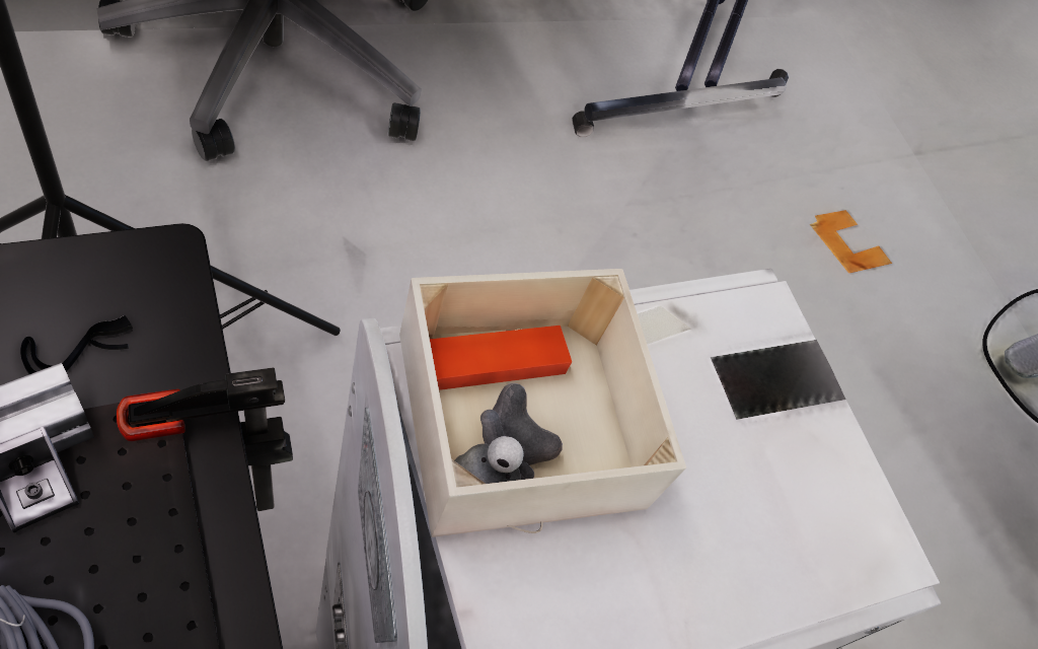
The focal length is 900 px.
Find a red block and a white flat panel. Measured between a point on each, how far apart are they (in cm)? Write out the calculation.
Red block: pixel (454, 362), depth ≈ 53.4 cm
White flat panel: pixel (374, 438), depth ≈ 51.4 cm
Offset in the image plane ≈ 6.2 cm
Depth offset = 53.4 − 51.4 = 2.0 cm
Straight-line distance = √(offset in the image plane² + depth offset²) = √(6.2² + 2.0²) = 6.5 cm
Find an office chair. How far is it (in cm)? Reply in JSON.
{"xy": [254, 16], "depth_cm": 163.9}
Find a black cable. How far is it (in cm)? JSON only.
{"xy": [113, 329], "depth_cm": 65.0}
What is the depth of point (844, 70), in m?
2.181
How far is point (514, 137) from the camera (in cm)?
182.3
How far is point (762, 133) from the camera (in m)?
1.995
